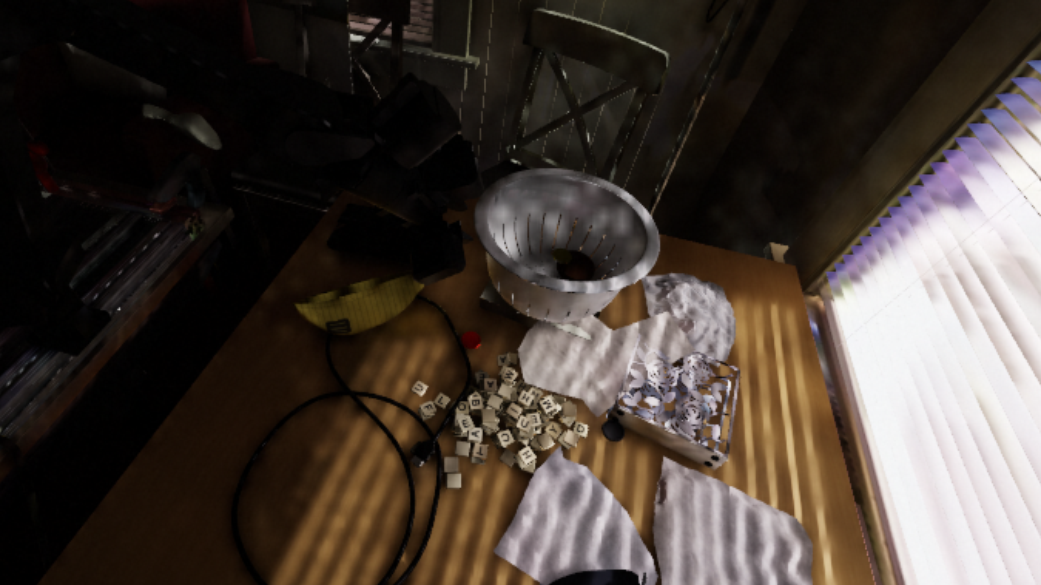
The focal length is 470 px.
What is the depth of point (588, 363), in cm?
70.9
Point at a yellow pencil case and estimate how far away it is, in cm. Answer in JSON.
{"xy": [346, 317], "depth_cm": 71.0}
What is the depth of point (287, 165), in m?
1.418
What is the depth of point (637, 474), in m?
0.622
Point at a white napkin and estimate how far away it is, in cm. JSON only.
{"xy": [751, 581], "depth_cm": 54.2}
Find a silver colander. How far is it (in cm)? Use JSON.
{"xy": [537, 292], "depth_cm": 63.8}
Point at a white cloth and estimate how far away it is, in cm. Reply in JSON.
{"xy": [572, 528], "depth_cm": 56.8}
